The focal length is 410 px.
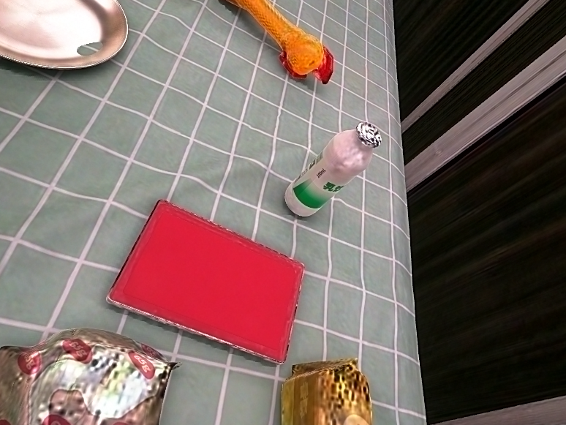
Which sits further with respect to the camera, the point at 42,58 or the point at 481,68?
the point at 481,68

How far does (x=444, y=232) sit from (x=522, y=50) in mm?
370

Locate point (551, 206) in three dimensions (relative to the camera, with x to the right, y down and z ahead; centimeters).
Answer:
(41.1, -0.9, 60.1)

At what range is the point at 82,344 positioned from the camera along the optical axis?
0.241 meters

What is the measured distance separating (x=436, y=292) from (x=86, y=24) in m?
0.719

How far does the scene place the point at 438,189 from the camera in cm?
73.6

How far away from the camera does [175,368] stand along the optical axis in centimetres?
27.8

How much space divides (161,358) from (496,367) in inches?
28.12

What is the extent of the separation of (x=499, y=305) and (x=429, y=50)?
0.786 metres

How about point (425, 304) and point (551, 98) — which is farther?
point (425, 304)

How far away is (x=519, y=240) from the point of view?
0.650 meters

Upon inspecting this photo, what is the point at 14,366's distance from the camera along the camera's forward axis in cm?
23.3

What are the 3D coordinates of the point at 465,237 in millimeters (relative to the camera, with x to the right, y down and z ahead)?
(331, 45, 725)

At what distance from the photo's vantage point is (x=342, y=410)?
0.903ft

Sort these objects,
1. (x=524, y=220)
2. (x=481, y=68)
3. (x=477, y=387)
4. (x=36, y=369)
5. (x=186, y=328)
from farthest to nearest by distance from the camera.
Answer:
1. (x=481, y=68)
2. (x=477, y=387)
3. (x=524, y=220)
4. (x=186, y=328)
5. (x=36, y=369)

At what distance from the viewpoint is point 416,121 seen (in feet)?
3.895

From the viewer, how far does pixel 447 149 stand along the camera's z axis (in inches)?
27.77
